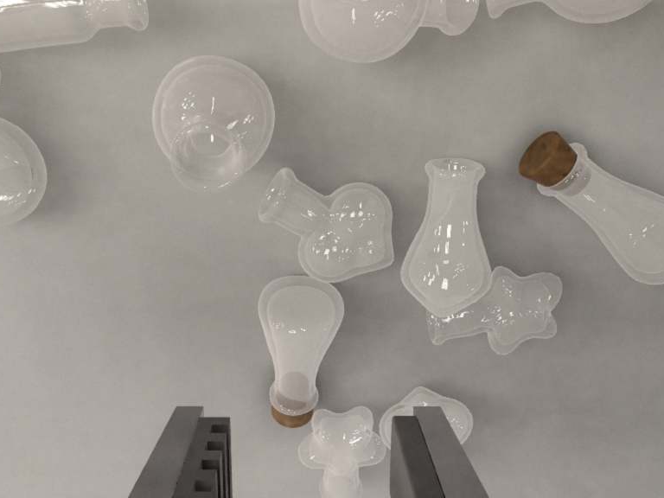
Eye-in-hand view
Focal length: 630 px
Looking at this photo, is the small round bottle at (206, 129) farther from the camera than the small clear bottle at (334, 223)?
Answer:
no
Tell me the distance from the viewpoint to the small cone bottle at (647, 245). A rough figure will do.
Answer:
The small cone bottle at (647, 245) sits about 11 centimeters away.
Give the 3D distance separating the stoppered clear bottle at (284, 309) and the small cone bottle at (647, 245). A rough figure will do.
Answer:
Roughly 6 centimeters in a straight line.
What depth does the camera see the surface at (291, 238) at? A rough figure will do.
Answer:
Approximately 12 centimeters.
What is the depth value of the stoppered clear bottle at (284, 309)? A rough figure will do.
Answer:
11 centimeters from the camera.
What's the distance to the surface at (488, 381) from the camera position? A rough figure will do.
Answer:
About 14 centimeters.
